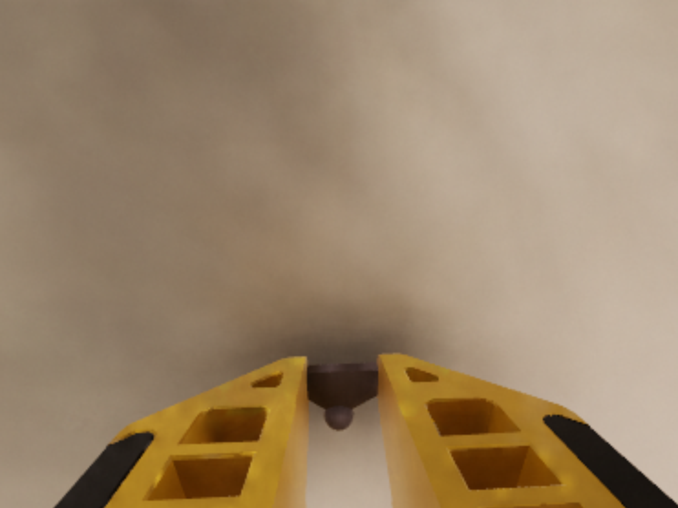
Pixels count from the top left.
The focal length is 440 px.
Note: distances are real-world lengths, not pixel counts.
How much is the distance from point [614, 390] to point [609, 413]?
9 mm.
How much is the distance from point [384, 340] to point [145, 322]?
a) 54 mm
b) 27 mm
a
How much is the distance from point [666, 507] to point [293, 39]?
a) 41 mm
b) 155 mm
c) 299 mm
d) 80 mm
d
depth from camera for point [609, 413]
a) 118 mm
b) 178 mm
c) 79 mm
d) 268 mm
a
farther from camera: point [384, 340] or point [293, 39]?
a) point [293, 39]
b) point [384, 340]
b
